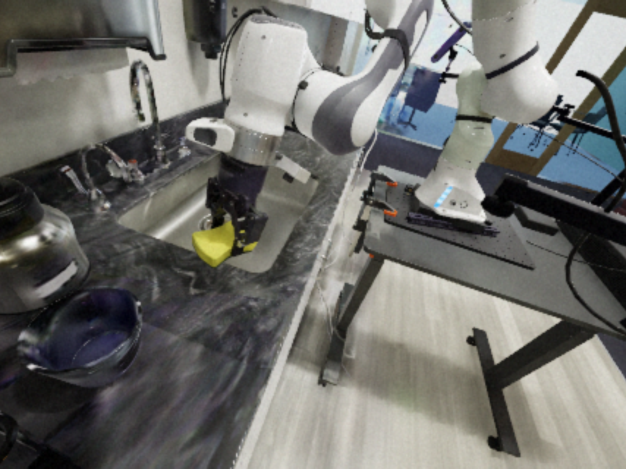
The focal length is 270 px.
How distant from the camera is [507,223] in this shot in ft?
3.233

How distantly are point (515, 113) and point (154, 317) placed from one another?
865 millimetres

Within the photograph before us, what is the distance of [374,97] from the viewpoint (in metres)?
0.360

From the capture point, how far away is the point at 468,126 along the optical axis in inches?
29.04

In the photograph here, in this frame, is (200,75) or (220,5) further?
(200,75)

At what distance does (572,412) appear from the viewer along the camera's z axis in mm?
1415

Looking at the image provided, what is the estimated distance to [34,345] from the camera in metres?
0.316

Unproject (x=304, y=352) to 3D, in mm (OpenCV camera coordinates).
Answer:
(-48, 599, 1355)

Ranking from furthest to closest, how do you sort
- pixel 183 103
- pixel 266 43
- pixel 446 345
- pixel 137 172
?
pixel 446 345, pixel 183 103, pixel 137 172, pixel 266 43

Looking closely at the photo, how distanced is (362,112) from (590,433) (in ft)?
6.504

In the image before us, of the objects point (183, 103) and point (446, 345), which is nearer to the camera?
point (183, 103)

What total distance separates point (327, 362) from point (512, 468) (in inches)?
34.50

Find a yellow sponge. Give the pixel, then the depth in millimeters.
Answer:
(217, 249), 455 millimeters

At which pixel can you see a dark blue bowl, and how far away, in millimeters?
[84, 343], 390 millimeters

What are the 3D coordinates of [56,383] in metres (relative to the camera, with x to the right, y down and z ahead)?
(-0.348, 0.202, 0.351)

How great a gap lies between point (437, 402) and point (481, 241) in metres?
0.911

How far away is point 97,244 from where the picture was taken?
1.773 ft

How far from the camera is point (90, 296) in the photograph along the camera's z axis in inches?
14.72

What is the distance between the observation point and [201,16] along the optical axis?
76.9 centimetres
